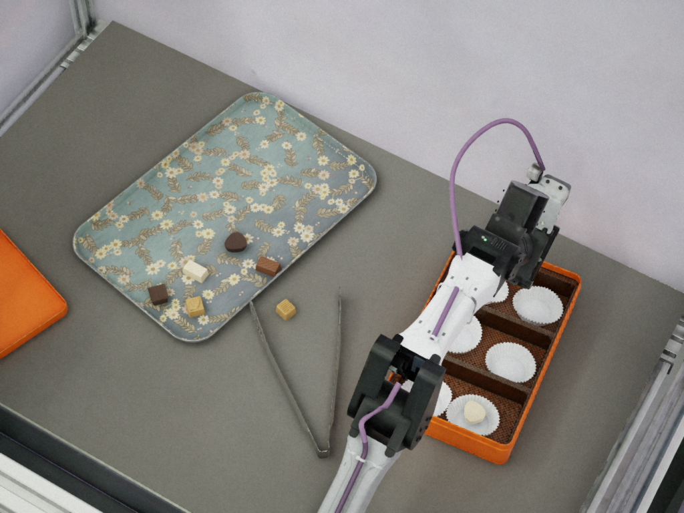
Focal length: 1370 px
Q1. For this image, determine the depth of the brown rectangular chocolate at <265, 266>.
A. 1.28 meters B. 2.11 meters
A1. B.

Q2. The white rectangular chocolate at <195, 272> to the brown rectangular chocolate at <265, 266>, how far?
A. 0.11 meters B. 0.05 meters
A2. A.

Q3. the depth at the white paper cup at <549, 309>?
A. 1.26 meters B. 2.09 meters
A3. B.

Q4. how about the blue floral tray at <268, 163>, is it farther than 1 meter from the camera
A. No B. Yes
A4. B.

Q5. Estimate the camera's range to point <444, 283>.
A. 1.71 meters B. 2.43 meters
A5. A.

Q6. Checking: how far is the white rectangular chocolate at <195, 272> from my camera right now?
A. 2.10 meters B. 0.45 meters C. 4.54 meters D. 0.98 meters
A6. A.

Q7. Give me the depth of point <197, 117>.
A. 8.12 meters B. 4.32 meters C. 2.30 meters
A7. C.

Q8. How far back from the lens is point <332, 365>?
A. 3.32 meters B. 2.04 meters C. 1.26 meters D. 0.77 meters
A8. B.

